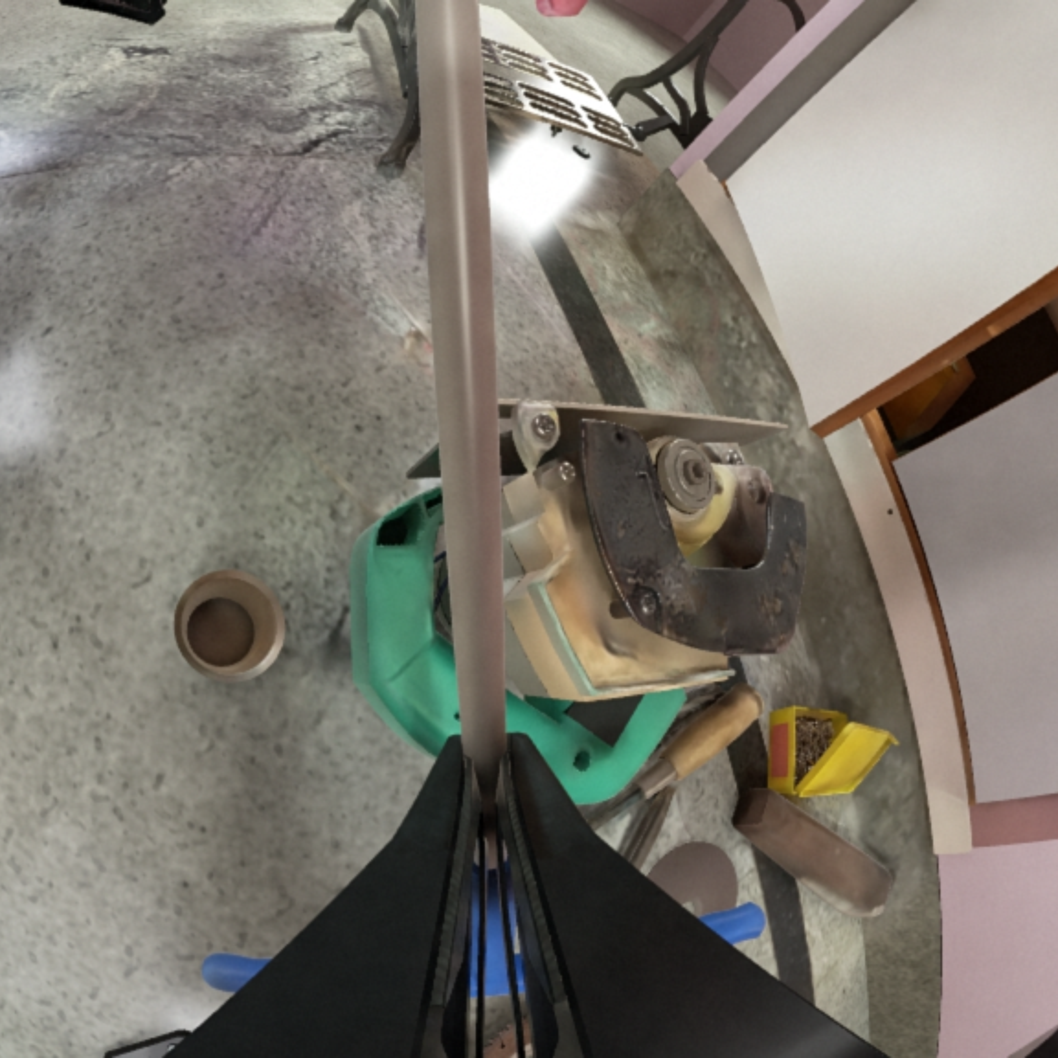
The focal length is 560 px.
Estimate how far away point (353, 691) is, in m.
0.32
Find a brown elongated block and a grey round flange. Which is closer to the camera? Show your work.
Brown elongated block: pixel (812, 851), depth ~ 37.6 cm
Grey round flange: pixel (675, 476), depth ~ 20.9 cm
Comparison: 20.9 < 37.6
Closer to the camera: grey round flange
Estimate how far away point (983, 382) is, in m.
0.57
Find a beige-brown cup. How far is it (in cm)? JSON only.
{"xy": [215, 638], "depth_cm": 29.3}
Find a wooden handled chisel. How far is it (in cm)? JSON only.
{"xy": [715, 722], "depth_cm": 36.4}
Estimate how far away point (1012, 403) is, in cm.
29.3
